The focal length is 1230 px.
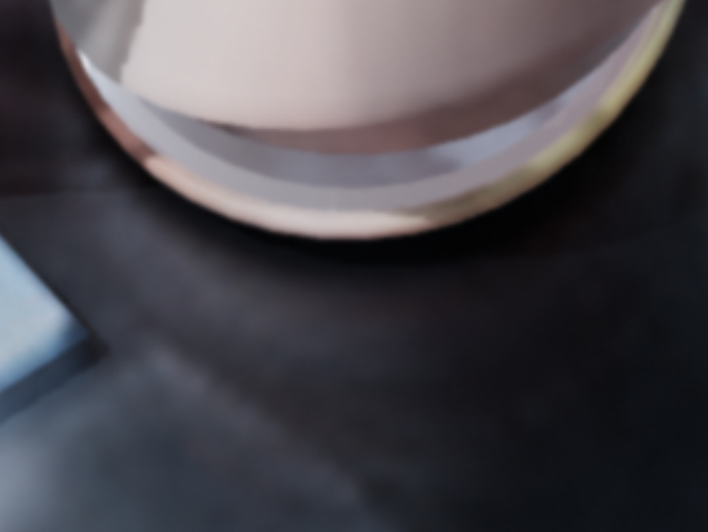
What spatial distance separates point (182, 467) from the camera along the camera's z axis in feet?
0.584

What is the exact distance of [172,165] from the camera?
203 millimetres

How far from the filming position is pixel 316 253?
20.3 centimetres

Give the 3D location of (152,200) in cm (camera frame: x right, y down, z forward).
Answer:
(-3.4, -1.1, 20.8)

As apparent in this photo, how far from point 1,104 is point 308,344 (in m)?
0.076

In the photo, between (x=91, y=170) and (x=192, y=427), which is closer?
(x=192, y=427)

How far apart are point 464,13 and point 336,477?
68 mm

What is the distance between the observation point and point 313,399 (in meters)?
0.186

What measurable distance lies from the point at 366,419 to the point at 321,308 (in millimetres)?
21

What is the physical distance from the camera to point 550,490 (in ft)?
0.586

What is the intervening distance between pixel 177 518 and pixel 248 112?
2.31 inches

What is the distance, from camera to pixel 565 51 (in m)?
0.179

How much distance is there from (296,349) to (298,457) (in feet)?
0.062

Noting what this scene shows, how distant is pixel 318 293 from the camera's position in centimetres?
19.8

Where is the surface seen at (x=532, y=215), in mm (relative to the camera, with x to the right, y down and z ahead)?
(30, -8, 210)

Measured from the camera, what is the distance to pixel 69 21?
20.2cm

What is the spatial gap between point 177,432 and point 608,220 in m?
0.081

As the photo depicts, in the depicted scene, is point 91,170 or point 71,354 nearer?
point 71,354

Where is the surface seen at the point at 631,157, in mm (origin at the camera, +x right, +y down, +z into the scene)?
(48, -19, 219)

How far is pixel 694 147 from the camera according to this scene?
0.724 feet

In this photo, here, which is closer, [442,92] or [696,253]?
[442,92]
